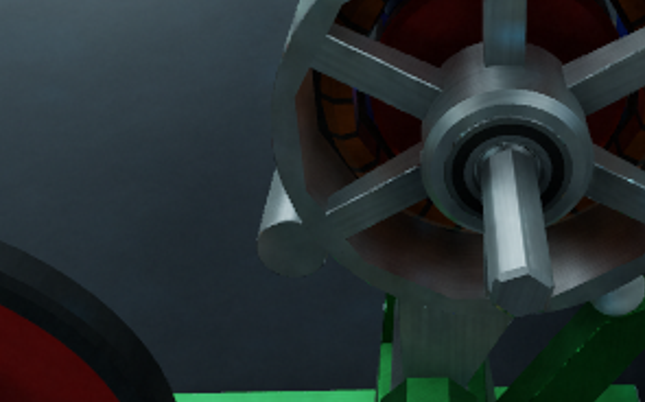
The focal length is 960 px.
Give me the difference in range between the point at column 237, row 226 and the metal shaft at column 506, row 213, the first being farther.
12.1 inches.
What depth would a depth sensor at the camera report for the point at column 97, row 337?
7.3 inches.
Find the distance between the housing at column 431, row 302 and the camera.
8.7 inches.
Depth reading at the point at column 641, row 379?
14.3 inches.
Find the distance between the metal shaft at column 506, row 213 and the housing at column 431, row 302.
2.4 inches.
